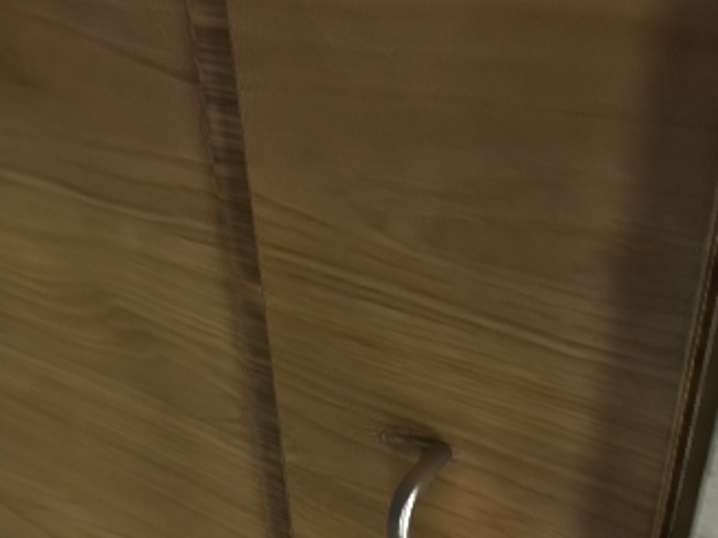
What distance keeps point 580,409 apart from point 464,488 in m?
0.061

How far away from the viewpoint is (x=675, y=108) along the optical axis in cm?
17.6

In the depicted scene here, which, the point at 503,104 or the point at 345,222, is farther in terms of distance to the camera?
the point at 345,222

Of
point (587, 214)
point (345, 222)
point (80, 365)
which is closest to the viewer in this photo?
point (587, 214)

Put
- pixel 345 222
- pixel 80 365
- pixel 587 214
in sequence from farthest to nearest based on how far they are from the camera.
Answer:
pixel 80 365
pixel 345 222
pixel 587 214

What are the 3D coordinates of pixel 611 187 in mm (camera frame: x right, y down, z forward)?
(63, -20, 192)

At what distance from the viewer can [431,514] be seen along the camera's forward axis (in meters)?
0.282

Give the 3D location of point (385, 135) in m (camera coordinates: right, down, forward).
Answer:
(0.008, -0.038, 0.226)

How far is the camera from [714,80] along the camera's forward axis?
16.8cm

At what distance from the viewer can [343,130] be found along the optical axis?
0.768 feet

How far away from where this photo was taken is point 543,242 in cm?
21.0

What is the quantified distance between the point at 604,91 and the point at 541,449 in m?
0.113

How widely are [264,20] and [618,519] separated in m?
0.183

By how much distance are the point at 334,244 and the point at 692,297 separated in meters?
0.112

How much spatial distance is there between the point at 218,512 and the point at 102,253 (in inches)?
5.26

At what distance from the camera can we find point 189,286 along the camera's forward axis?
1.040ft

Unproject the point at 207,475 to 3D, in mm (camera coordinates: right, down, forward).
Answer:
(-69, 96, 368)

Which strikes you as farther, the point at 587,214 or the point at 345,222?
the point at 345,222

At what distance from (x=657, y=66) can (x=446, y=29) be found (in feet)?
0.179

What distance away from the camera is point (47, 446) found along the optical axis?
1.481ft

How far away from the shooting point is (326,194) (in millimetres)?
248

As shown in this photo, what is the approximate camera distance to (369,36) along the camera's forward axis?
0.709ft
